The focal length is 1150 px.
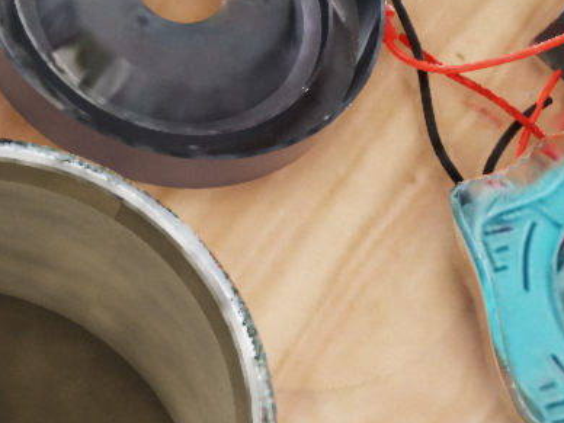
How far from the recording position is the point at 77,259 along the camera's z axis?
295mm

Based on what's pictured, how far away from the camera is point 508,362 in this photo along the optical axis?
402 millimetres

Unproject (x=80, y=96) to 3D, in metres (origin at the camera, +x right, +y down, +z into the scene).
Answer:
(-0.070, -0.040, 0.395)

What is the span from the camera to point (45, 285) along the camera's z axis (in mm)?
329

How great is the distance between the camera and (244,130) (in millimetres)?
411

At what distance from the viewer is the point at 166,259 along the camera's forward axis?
0.683ft

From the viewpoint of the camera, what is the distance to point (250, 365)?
196 mm

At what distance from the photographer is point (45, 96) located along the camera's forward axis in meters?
0.376

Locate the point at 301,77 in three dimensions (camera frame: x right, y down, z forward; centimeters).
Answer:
(0.7, -5.0, 43.6)

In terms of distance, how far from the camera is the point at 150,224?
20.3 centimetres

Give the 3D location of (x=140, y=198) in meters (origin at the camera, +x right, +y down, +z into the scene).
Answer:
(-0.025, -0.002, 0.203)

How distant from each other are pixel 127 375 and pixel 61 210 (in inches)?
4.24

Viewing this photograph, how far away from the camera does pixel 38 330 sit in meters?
0.345
